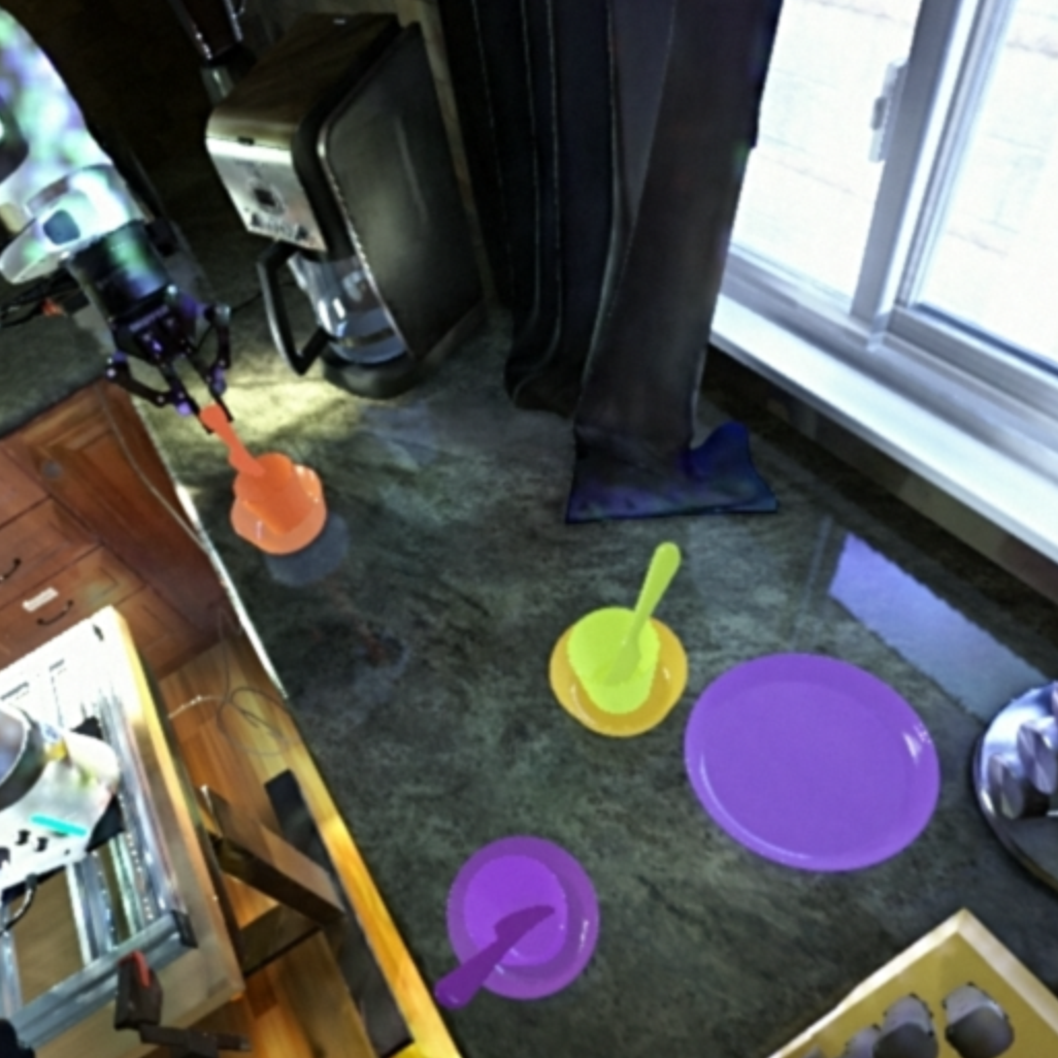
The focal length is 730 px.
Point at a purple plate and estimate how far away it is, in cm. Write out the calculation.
Location: (776, 724)
Endpoints: (811, 656), (811, 870)
Apparent size = 870 - 656 = 214 px
Physical size ≈ 18.3 cm
Depth = focal length · physical size / apparent size = 730 · 18.3 / 214 = 62.4 cm
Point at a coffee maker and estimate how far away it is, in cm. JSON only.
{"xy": [374, 151], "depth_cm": 79.0}
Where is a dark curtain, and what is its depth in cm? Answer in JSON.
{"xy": [597, 83], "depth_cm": 67.0}
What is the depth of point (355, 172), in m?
0.785
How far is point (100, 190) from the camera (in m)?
0.603
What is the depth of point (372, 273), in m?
0.862
